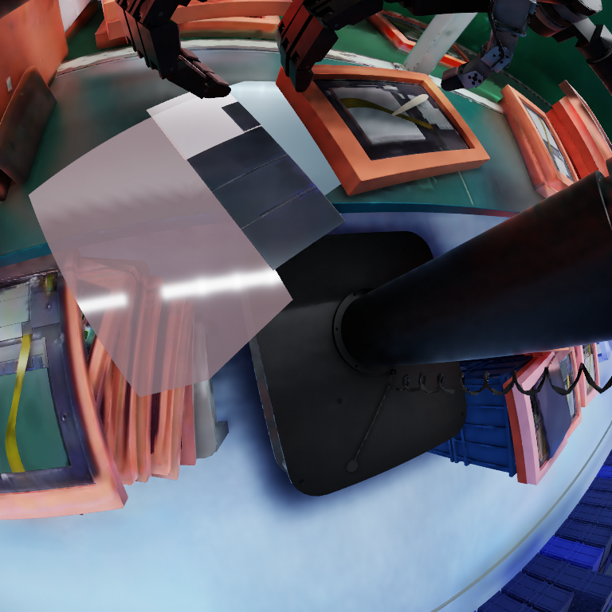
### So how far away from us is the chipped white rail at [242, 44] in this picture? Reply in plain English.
36.2cm from the camera.

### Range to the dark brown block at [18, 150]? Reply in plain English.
The camera is 19.9cm from the dark brown block at [18, 150].

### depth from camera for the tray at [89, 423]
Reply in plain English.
I'd estimate 25.3cm.

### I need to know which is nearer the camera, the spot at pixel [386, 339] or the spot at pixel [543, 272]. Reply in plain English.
Closer: the spot at pixel [543, 272]

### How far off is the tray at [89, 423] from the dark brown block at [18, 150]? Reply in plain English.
About 32.9cm.

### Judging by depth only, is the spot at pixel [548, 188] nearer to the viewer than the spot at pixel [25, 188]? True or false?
false

